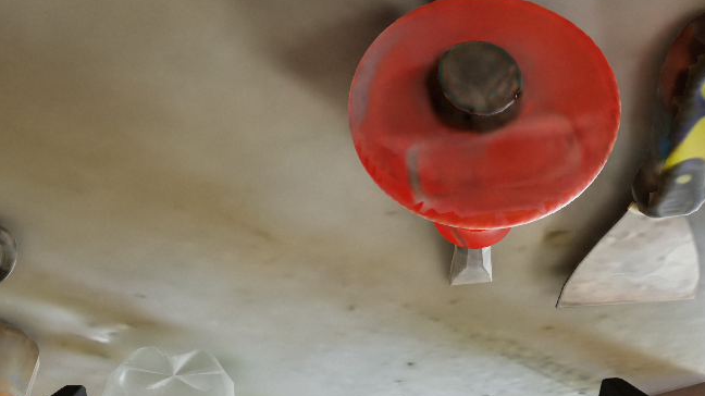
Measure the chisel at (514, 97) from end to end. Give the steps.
Actual size ≈ 7.6 cm
Opposite edges: (386, 193), (592, 40)
Apparent size = √((592 - 386)² + (193 - 40)²) = 257 px
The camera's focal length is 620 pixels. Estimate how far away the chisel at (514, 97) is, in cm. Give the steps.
Distance from the camera = focal length × actual size / apparent size = 620 × 7.6 / 257 = 18.3 cm
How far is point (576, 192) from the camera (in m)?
0.16
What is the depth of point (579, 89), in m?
0.18
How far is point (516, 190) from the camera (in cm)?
16.4
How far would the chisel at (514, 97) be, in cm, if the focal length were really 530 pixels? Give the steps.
Distance from the camera = focal length × actual size / apparent size = 530 × 7.6 / 257 = 15.7 cm
